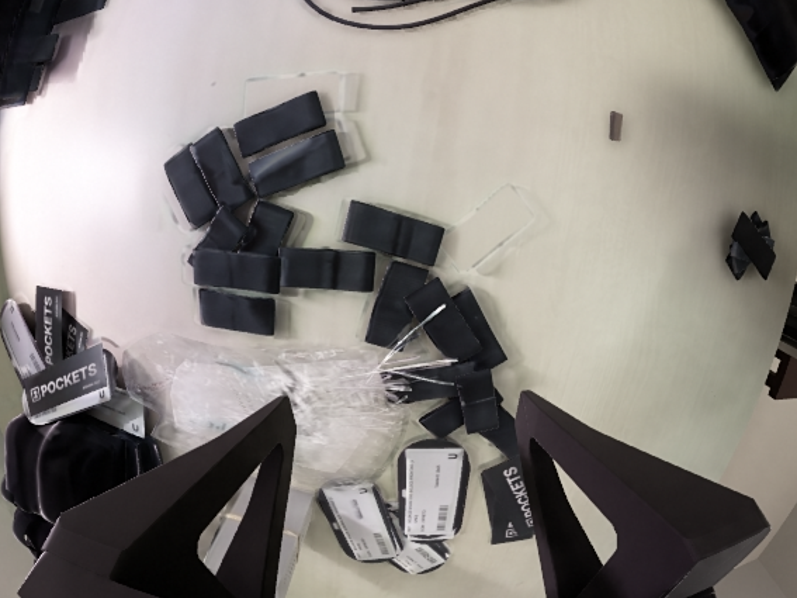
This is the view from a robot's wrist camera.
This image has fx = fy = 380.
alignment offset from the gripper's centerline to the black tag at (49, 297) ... left 30 centimeters, down 1 centimeter
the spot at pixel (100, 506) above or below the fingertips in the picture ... below
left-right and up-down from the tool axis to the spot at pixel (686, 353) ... right 23 centimeters, down 7 centimeters
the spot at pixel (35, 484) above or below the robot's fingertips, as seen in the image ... below
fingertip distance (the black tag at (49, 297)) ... 33 centimeters
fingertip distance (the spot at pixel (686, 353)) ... 27 centimeters
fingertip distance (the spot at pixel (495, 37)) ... 22 centimeters
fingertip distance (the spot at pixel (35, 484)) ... 35 centimeters
